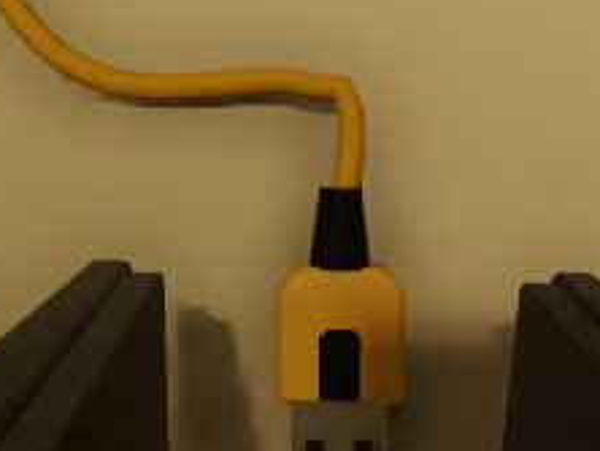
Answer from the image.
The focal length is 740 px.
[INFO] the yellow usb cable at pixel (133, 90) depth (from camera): 0.09 meters.
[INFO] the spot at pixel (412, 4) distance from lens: 0.09 meters.
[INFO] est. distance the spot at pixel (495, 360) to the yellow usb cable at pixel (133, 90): 0.06 meters.
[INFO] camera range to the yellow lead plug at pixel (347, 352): 0.09 meters.
